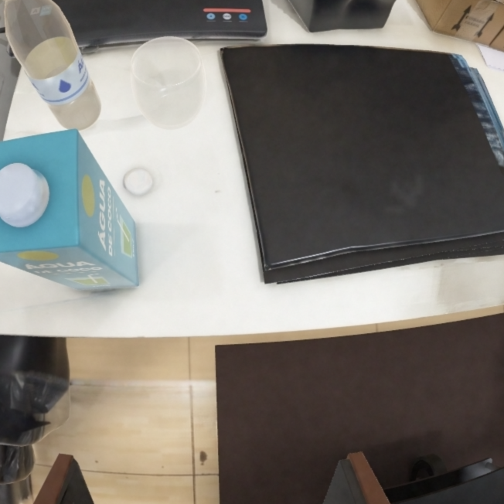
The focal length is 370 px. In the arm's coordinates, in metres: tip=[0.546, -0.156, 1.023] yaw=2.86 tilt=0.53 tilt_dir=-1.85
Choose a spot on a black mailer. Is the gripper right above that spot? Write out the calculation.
Black mailer: pixel (405, 262)
Spot straight below the gripper: (206, 347)
Offset right in the picture: about 0.239 m
Offset up in the picture: about 0.121 m
Picture right, in the arm's axes = (cos(yaw), sin(yaw)) = (cos(2.86), sin(2.86)) = (-0.961, 0.278)
Picture up, in the arm's axes = (-sin(yaw), cos(yaw)) = (-0.278, -0.961)
Move = offset right * picture right + offset up * picture up = 0.239 * (-0.961, 0.278) + 0.121 * (-0.278, -0.961) = (-0.263, -0.050) m
New position = tip + move = (0.546, -0.156) + (-0.263, -0.050) = (0.283, -0.206) m
Length of the move = sqrt((-0.263)^2 + (-0.050)^2) = 0.268 m
Lined up (within 0.02 m)? 0.268 >= 0.02, so no
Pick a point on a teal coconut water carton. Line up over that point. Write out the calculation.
Teal coconut water carton: pixel (54, 246)
Spot straight below the gripper: (206, 347)
Offset right in the picture: about -0.091 m
Offset up in the picture: about 0.096 m
Picture right, in the arm's axes = (cos(yaw), sin(yaw)) = (cos(2.86), sin(2.86)) = (-0.961, 0.278)
Picture up, in the arm's axes = (-sin(yaw), cos(yaw)) = (-0.278, -0.961)
Move = offset right * picture right + offset up * picture up = -0.091 * (-0.961, 0.278) + 0.096 * (-0.278, -0.961) = (0.061, -0.118) m
New position = tip + move = (0.546, -0.156) + (0.061, -0.118) = (0.607, -0.274) m
Length of the move = sqrt(0.061^2 + (-0.118)^2) = 0.133 m
Already lined up (within 0.02 m)? 0.133 >= 0.02, so no
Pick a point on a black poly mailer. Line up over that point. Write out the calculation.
Black poly mailer: pixel (345, 157)
Spot straight below the gripper: (206, 347)
Offset right in the picture: about 0.170 m
Offset up in the picture: about 0.251 m
Picture right, in the arm's axes = (cos(yaw), sin(yaw)) = (cos(2.86), sin(2.86)) = (-0.961, 0.278)
Picture up, in the arm's axes = (-sin(yaw), cos(yaw)) = (-0.278, -0.961)
Move = offset right * picture right + offset up * picture up = 0.170 * (-0.961, 0.278) + 0.251 * (-0.278, -0.961) = (-0.233, -0.194) m
New position = tip + move = (0.546, -0.156) + (-0.233, -0.194) = (0.313, -0.350) m
Length of the move = sqrt((-0.233)^2 + (-0.194)^2) = 0.303 m
Already lined up (within 0.02 m)? 0.303 >= 0.02, so no
